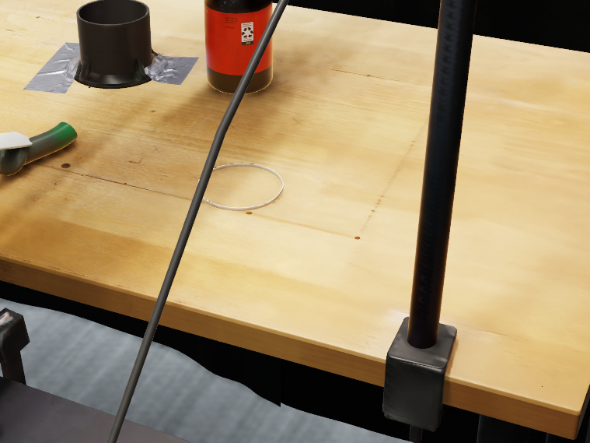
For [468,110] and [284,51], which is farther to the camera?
[284,51]

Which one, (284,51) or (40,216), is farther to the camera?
(284,51)

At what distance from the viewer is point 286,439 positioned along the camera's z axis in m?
2.025

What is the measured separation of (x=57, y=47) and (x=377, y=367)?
0.647 metres

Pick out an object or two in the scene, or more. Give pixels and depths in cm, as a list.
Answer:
- black bottle holder (109, 22): 129.8 cm

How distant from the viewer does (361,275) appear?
960 millimetres

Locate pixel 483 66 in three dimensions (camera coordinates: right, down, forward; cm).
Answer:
(20.8, -17.1, 129.2)

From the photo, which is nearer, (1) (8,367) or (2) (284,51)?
(1) (8,367)

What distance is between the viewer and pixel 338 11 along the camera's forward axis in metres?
1.638

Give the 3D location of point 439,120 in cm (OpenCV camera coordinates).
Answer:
(9.4, -6.6, 76.1)

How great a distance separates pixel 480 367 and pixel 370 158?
313 mm

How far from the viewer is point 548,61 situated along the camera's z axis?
1304 millimetres

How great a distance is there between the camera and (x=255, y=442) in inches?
79.45

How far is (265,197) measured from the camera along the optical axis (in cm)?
106.2

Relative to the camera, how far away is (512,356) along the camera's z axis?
0.876 m

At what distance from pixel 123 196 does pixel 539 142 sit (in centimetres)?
40.9

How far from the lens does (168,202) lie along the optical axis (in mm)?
1054

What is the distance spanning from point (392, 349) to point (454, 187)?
0.463 ft
